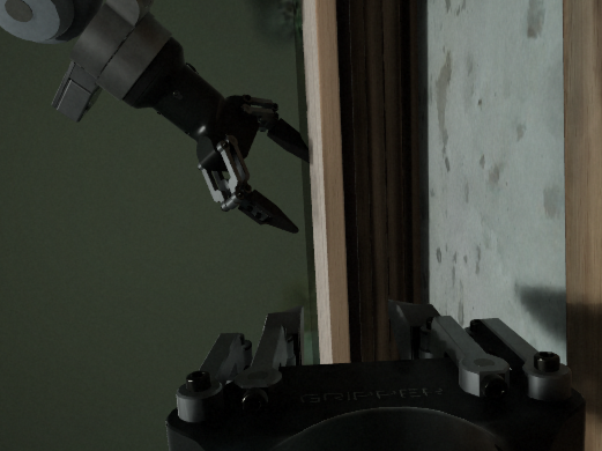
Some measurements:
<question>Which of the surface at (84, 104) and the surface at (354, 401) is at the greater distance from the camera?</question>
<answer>The surface at (84, 104).</answer>
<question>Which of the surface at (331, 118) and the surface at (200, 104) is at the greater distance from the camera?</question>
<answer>The surface at (200, 104).</answer>
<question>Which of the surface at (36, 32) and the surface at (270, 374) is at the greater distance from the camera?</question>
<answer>The surface at (36, 32).</answer>
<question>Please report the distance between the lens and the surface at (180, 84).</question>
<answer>18.3 inches.</answer>
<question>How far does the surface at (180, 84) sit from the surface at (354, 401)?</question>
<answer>15.6 inches.</answer>
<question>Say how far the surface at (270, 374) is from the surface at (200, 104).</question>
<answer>15.1 inches.</answer>
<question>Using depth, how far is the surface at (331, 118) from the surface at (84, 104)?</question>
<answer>9.4 inches.</answer>
